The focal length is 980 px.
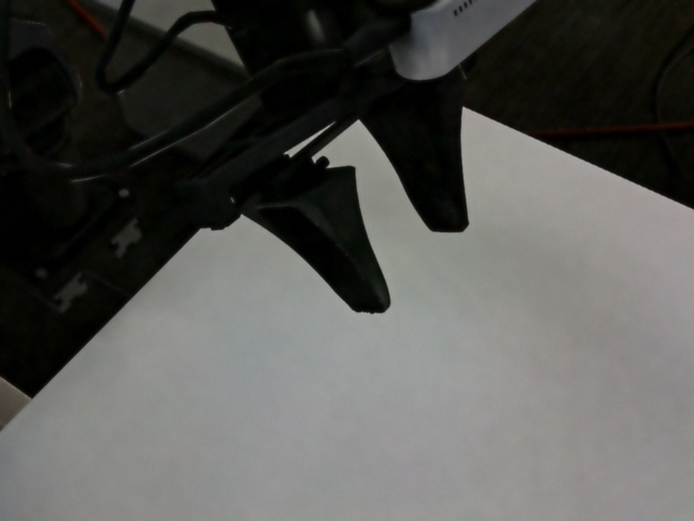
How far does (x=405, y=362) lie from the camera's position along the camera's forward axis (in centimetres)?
80.0

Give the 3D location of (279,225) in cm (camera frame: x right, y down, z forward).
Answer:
(-2.8, -1.4, 40.0)

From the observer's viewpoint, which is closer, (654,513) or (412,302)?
(654,513)

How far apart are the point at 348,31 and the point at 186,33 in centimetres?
117.1

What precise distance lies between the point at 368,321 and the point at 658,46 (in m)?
1.54

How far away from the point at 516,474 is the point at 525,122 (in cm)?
135.7

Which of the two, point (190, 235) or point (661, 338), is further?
point (190, 235)

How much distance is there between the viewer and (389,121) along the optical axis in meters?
0.43

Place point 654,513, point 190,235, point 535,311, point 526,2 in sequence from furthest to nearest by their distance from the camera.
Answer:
point 190,235
point 535,311
point 654,513
point 526,2

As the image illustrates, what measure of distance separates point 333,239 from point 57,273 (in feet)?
1.47

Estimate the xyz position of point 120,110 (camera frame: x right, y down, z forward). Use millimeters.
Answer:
(-477, -317, 2061)

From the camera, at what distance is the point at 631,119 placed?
199.3 centimetres

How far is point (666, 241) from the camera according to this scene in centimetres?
86.6

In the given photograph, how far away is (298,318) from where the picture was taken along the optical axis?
0.83 m

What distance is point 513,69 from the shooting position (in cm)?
209.4

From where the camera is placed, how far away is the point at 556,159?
3.047 feet

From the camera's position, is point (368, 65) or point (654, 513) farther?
point (654, 513)

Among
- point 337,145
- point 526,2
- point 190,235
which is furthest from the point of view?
point 190,235

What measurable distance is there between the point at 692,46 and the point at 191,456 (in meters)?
1.72

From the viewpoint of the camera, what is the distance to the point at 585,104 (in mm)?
2023

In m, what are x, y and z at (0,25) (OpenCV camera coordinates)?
(-0.127, -0.086, 0.357)

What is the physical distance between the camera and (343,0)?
14.39 inches

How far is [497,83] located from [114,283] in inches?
35.36
